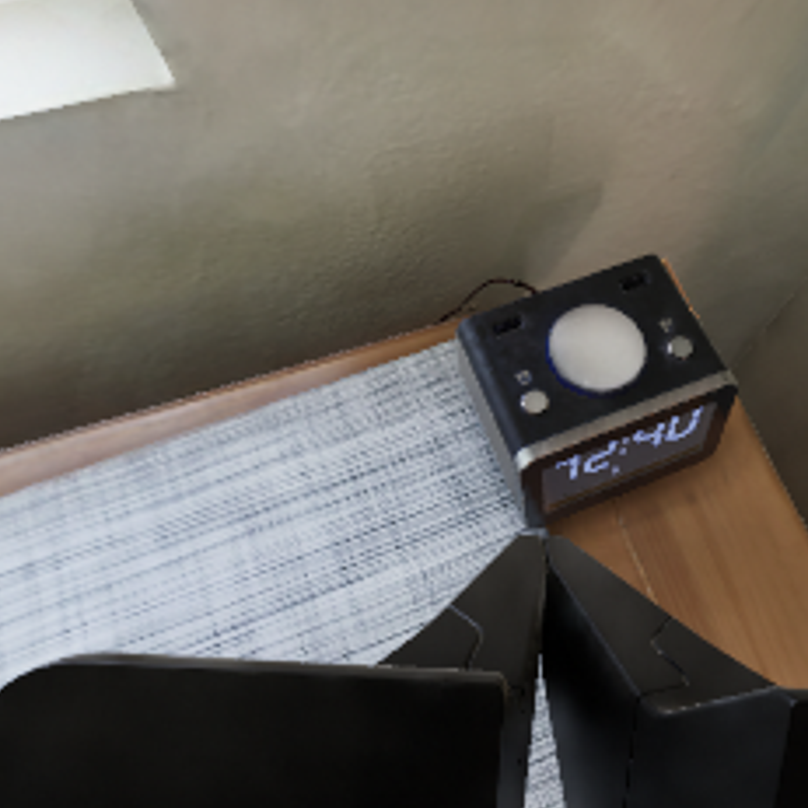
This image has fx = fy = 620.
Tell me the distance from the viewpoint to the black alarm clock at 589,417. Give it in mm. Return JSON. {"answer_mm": 243}
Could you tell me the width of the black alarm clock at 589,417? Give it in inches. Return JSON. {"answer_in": 4.0}
